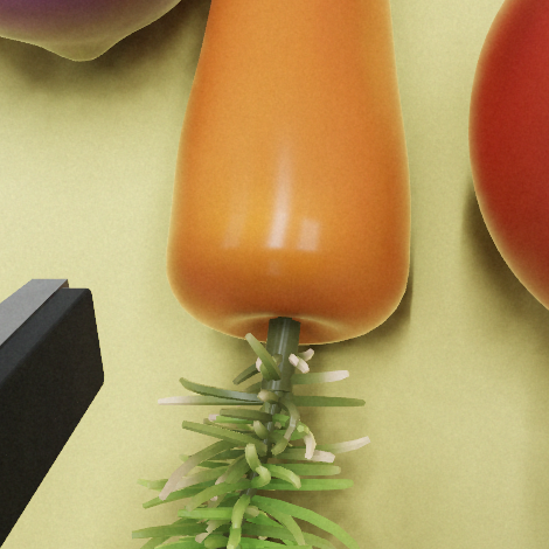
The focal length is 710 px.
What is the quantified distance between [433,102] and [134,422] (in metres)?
0.100

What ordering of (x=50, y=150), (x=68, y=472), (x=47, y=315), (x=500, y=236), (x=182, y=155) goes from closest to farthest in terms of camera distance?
(x=47, y=315)
(x=500, y=236)
(x=182, y=155)
(x=68, y=472)
(x=50, y=150)

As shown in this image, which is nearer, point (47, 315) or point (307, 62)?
point (47, 315)

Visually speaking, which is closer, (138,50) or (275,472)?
(275,472)

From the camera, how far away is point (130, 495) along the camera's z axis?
0.538ft

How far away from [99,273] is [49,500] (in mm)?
55

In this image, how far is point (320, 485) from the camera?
12.5 centimetres

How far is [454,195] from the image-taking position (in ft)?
0.507

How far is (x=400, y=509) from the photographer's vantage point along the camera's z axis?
0.143 metres

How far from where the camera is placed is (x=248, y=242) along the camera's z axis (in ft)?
0.383

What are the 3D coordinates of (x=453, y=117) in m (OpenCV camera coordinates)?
(0.040, -0.035, 0.158)

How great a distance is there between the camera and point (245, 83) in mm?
127

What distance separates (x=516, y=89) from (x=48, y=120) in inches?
5.25

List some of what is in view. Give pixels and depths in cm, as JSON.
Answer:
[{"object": "orange carrot", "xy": [293, 214], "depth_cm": 11.7}]

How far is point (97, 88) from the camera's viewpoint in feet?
0.629

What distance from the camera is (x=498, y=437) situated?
0.460 ft

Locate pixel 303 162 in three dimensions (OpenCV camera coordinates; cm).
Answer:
(0.5, -1.8, 11.9)

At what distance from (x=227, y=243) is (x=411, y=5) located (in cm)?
8.5
